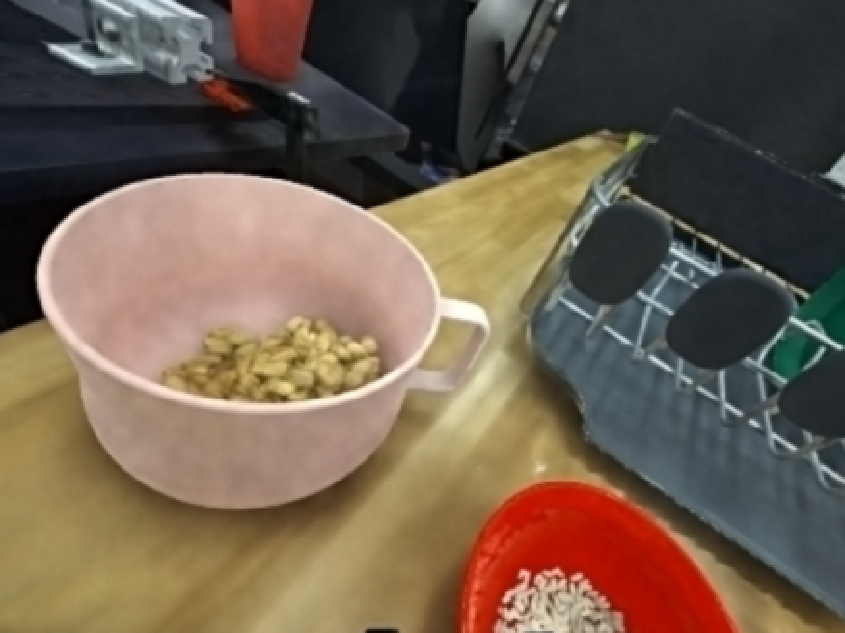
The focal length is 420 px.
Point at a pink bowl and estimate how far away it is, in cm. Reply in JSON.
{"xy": [147, 267], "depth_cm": 17.4}
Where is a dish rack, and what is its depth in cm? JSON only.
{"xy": [614, 336], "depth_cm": 27.6}
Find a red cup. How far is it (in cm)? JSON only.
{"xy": [267, 8], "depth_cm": 38.2}
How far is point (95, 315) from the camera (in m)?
0.15
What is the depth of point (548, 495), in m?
0.17
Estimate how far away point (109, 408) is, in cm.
12.2
